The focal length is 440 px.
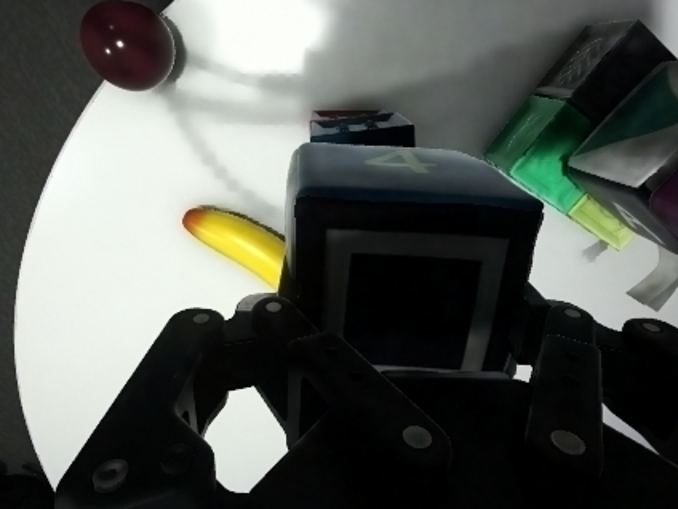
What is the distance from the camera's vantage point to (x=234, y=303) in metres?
0.39

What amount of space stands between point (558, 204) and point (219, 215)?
24.2 centimetres

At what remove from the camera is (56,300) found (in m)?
0.38

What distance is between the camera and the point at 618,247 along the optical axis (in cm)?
31.7

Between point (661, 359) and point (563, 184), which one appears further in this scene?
point (563, 184)

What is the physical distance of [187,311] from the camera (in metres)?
0.12

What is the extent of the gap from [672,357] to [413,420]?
75 mm

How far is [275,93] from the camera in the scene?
31.4 cm

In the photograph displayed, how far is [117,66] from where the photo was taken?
0.851ft

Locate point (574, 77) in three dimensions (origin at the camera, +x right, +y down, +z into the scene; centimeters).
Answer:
(15.2, -11.4, 28.6)

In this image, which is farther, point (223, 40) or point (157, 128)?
point (157, 128)

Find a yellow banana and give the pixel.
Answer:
[267,260]

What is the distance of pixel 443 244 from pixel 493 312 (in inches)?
1.18

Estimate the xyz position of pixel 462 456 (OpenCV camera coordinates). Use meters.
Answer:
(0.022, 0.036, 0.080)

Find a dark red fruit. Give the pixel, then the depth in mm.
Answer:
[111,48], 253 mm

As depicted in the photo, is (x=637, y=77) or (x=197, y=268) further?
(x=197, y=268)

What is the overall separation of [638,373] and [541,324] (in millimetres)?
26

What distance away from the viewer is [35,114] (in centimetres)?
100.2

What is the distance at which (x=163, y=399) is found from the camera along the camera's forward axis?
3.37 inches
